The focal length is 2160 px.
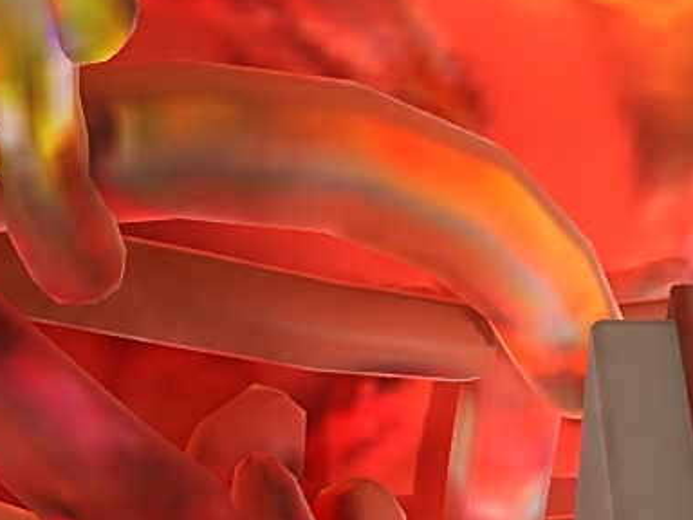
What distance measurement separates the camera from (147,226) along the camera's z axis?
14.3 centimetres

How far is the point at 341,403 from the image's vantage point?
152 mm

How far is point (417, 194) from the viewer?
5.12 inches

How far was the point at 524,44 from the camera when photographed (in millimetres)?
144

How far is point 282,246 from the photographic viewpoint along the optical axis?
0.144 meters

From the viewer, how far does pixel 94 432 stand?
12.8cm

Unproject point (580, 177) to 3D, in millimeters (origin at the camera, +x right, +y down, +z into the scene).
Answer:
(16, -6, 148)

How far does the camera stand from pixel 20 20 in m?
0.112

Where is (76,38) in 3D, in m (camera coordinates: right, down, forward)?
(-0.014, -0.012, 0.114)

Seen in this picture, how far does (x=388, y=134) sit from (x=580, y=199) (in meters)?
0.025

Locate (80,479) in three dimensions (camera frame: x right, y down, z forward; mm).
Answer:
(-16, 13, 128)

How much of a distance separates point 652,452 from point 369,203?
0.059 meters

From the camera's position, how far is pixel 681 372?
0.248 ft

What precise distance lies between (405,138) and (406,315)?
1.8 centimetres

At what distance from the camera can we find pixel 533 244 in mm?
135
